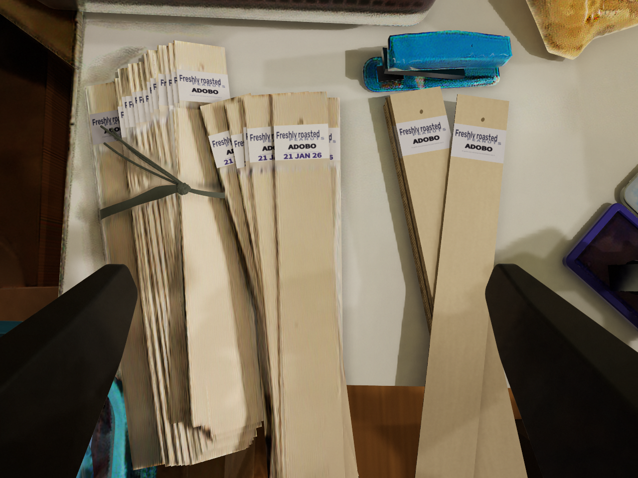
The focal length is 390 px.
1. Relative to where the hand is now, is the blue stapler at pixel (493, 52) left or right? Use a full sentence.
From the hand's current position, the blue stapler is to the right.
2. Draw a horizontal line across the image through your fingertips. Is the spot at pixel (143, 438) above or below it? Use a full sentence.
In the image, the spot at pixel (143, 438) is below the fingertips.
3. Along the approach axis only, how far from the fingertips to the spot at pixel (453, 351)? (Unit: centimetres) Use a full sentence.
The gripper's remaining advance to be level with the spot at pixel (453, 351) is 12.2 centimeters.
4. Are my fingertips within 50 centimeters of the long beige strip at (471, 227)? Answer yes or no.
yes
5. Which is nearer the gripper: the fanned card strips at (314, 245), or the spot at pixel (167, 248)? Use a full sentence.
From the fingertips, the nearer of the fanned card strips at (314, 245) and the spot at pixel (167, 248) is the fanned card strips at (314, 245).
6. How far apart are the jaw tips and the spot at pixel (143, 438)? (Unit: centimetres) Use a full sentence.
From the fingertips, the distance to the spot at pixel (143, 438) comes to 31.9 centimeters.
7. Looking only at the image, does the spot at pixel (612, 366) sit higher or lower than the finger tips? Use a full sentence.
The spot at pixel (612, 366) is lower in the image.
